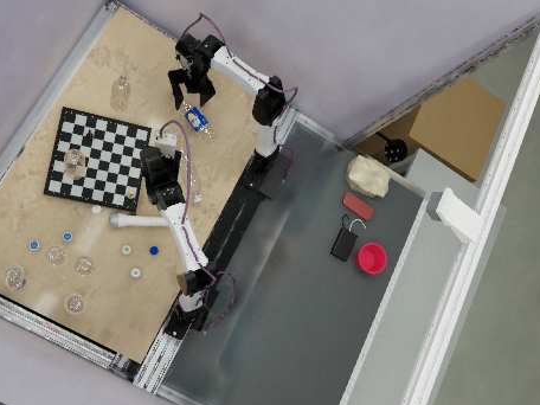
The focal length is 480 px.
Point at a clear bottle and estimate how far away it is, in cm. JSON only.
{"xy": [13, 282], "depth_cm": 139.0}
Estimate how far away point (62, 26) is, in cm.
151.1
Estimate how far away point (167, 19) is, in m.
1.81
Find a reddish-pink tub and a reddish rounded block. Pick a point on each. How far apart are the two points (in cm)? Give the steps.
Reddish-pink tub: pixel (375, 255), depth ~ 191.0 cm
Reddish rounded block: pixel (355, 204), depth ~ 191.7 cm
Gap in the image plane ~ 21.6 cm
Depth gap = 191.7 - 191.0 = 0.7 cm
Distance = sqrt(gap in the image plane**2 + depth gap**2) = sqrt(21.6**2 + 0.7**2) = 21.6 cm
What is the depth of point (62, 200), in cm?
164.9
